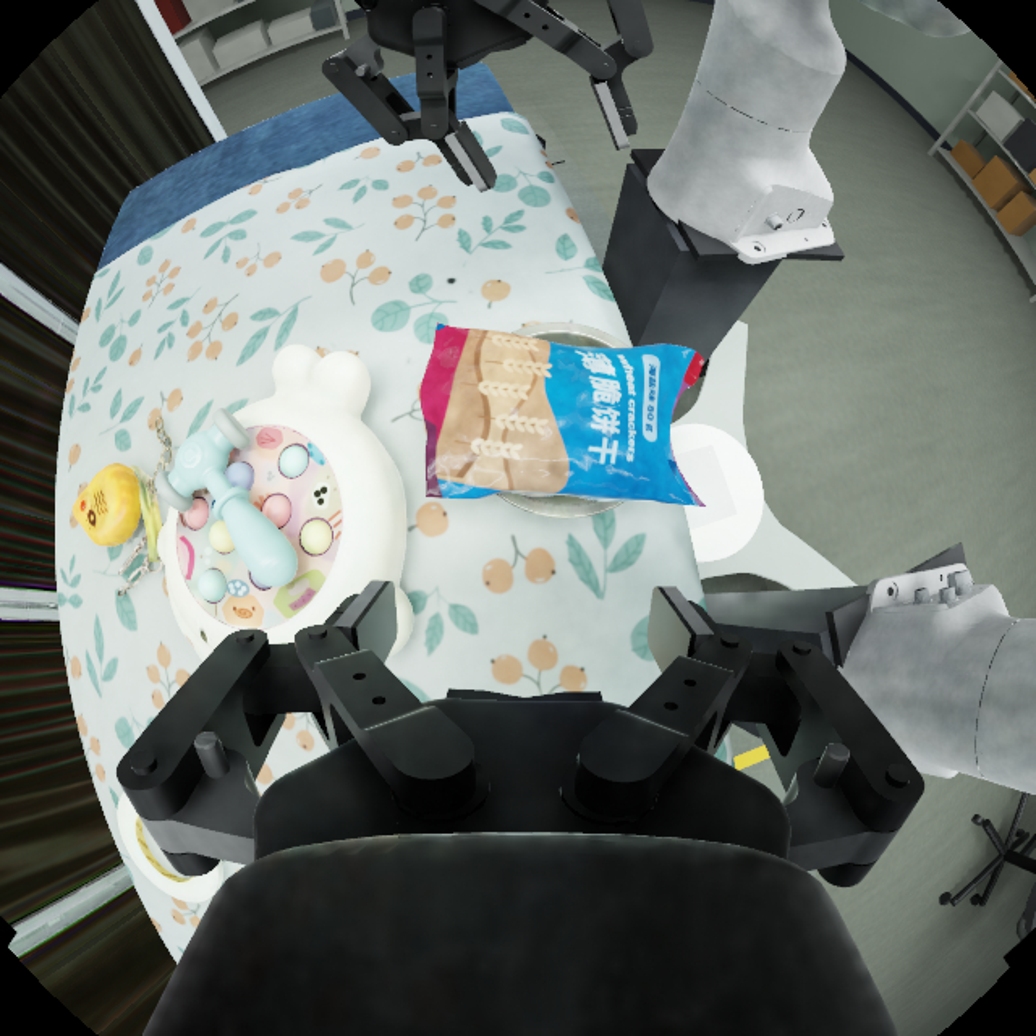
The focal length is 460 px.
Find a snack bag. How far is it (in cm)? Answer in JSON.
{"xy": [581, 445], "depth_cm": 24.4}
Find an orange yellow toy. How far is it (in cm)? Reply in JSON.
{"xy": [104, 512], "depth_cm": 28.6}
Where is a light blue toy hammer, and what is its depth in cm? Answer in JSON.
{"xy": [212, 444], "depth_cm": 25.0}
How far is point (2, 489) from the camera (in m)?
0.45
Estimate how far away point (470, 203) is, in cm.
36.8
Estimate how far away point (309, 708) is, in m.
0.10
